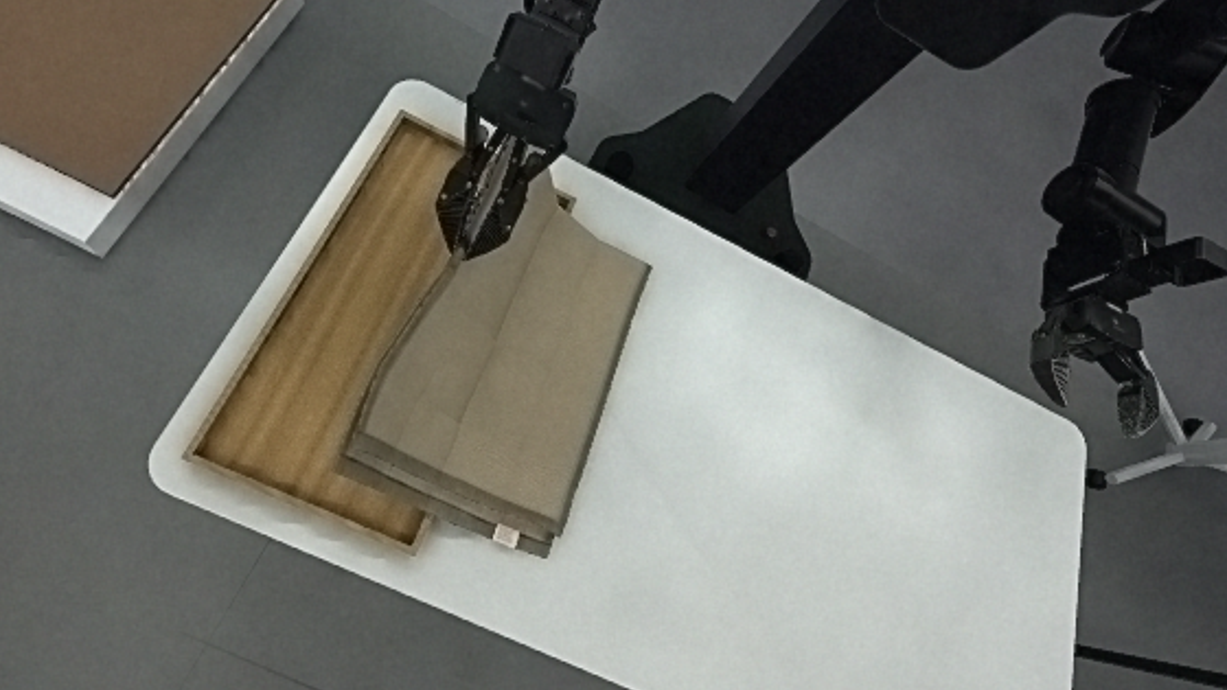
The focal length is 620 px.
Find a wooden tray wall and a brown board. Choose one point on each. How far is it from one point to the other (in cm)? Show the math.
Wooden tray wall: pixel (244, 371), depth: about 67.1 cm
Brown board: pixel (71, 88), depth: about 138.7 cm
Difference across the image: about 94.8 cm
Depth difference = 138.7 - 67.1 = 71.6 cm
Distance = sqrt(difference across the image^2 + depth difference^2) = sqrt(94.8^2 + 71.6^2) = 118.8 cm
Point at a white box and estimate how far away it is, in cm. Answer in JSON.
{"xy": [60, 202], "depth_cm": 133.3}
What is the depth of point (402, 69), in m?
1.749
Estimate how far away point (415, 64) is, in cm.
176.3
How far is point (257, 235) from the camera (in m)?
1.516
